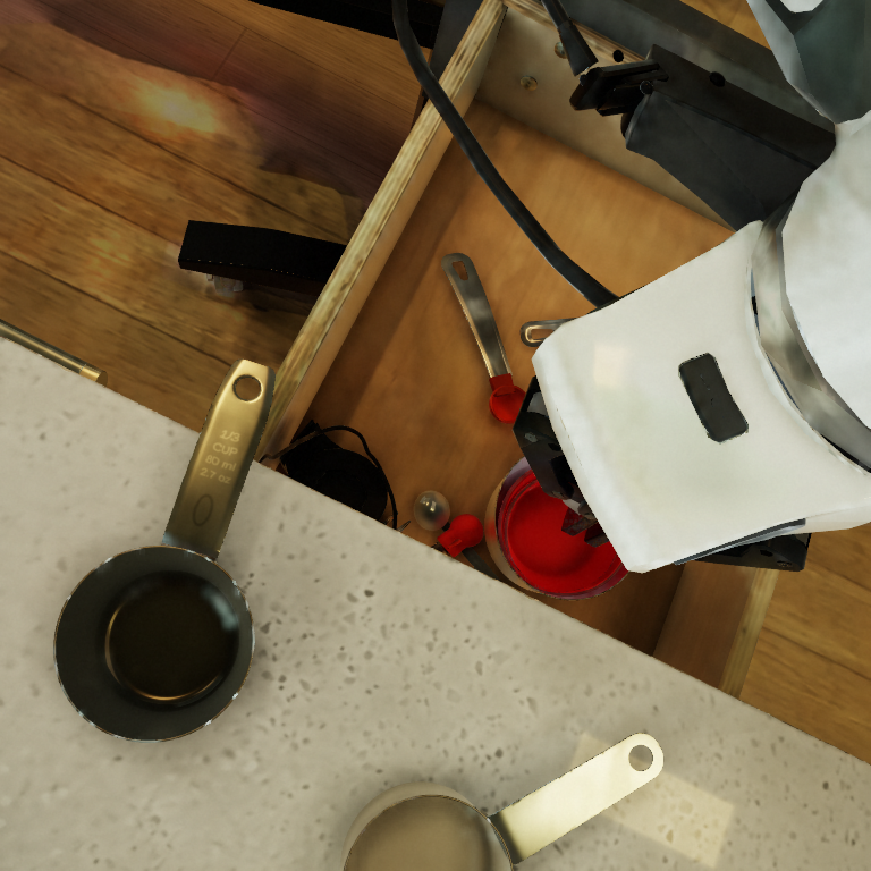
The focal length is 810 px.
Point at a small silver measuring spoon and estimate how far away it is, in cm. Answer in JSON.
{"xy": [433, 505], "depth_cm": 45.7}
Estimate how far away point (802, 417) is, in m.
0.187
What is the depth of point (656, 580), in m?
0.483
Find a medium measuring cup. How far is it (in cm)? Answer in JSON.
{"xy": [123, 650], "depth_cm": 28.5}
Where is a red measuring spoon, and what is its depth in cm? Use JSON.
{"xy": [504, 409], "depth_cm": 49.0}
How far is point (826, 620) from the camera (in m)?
1.318
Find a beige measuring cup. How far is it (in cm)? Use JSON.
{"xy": [428, 819], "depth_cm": 29.0}
